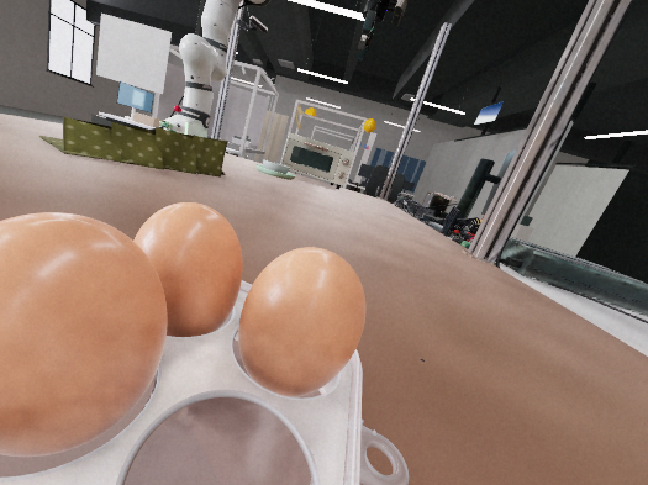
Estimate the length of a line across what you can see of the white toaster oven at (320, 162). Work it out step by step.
Real span ≈ 35.6 cm
Edge pixels: (283, 150), (348, 171)
Span in the image = √((348 - 283)² + (171 - 150)²) = 68 px
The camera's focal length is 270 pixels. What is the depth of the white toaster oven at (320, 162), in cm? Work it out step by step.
Depth = focal length × real span / span in the image = 270 × 35.6 / 68 = 141.4 cm
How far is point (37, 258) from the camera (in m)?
0.046
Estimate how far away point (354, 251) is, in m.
0.373
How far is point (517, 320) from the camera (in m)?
0.292
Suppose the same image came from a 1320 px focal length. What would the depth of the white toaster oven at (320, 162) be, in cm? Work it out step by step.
Depth = focal length × real span / span in the image = 1320 × 35.6 / 68 = 691.1 cm
